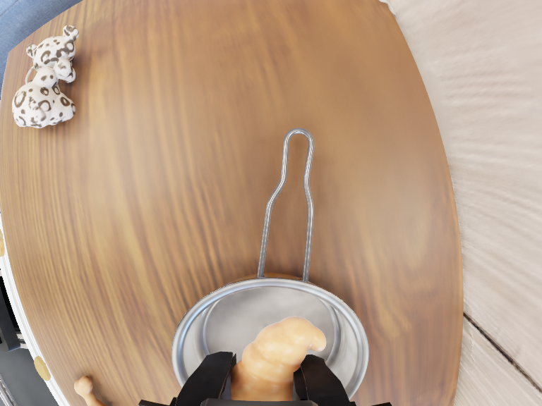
The gripper-frame move from the fingertips to the chicken drumstick is 13.5 centimetres to the left, 5.1 centimetres down and 1.6 centimetres forward.
